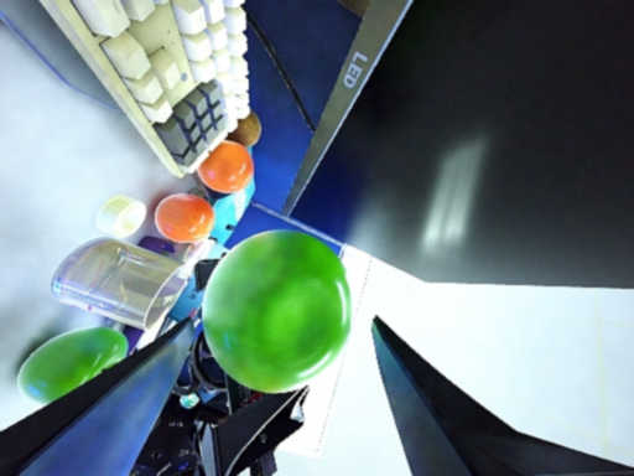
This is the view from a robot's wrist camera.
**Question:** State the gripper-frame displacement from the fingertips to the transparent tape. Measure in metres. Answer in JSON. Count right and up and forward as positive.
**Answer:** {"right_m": -0.190, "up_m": 0.012, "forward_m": 0.129}

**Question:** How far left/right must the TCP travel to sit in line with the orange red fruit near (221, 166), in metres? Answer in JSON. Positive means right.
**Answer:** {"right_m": -0.100}

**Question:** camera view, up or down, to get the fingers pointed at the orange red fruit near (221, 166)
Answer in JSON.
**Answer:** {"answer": "up"}

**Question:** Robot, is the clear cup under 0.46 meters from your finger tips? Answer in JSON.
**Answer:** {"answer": true}

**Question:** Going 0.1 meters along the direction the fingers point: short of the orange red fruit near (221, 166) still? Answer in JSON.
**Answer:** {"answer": true}

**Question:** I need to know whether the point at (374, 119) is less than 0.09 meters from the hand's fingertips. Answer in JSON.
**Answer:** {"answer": false}

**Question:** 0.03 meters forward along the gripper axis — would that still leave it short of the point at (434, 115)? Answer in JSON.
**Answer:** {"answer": true}

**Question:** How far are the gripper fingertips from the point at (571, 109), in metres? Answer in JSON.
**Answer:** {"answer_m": 0.179}

